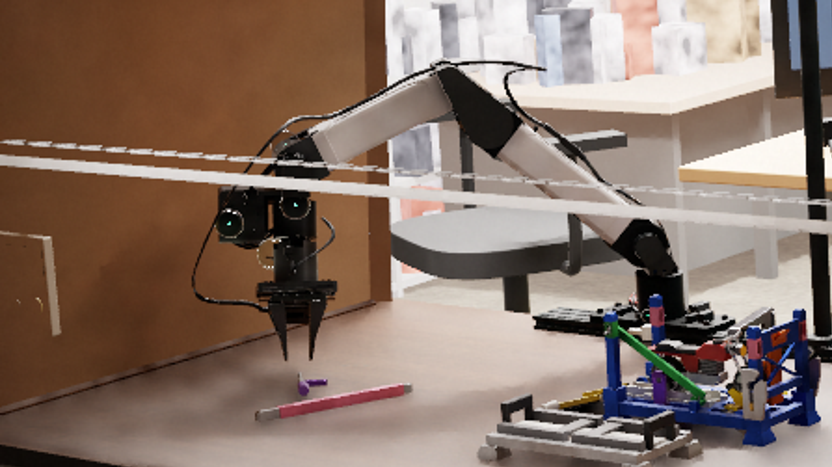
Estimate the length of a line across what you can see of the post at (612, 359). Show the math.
Physical size ≈ 9.1 cm
Opposite edges: (610, 312), (614, 388)
Size in the image = √((614 - 610)² + (388 - 312)²) = 76 px
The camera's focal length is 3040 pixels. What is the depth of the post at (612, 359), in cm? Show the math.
Depth = focal length · physical size / size in the image = 3040 · 9.1 / 76 = 364.0 cm
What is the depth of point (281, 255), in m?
3.904
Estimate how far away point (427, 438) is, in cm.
359.7
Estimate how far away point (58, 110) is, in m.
3.890
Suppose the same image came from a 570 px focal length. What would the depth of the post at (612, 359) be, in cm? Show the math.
Depth = focal length · physical size / size in the image = 570 · 9.1 / 76 = 68.2 cm
